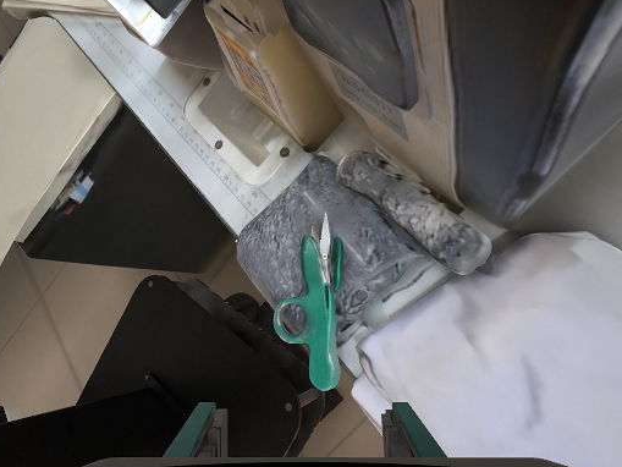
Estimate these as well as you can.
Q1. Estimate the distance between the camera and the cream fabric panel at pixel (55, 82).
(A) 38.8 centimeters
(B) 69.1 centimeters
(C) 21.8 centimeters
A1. B

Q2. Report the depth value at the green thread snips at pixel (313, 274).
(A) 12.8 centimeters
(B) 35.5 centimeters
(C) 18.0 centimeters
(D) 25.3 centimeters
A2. D

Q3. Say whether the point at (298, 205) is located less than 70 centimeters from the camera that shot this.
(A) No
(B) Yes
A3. B

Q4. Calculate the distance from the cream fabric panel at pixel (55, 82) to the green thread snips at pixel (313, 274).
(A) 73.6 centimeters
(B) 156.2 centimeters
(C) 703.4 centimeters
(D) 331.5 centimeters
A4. A

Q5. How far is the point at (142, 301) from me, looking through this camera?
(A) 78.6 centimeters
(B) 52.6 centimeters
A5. A

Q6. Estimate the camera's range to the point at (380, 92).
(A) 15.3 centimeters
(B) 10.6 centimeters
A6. A

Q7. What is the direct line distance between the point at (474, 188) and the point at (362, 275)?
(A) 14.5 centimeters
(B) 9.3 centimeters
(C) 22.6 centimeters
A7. B

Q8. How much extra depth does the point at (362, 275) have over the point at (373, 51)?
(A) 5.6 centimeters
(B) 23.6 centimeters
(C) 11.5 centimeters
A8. C

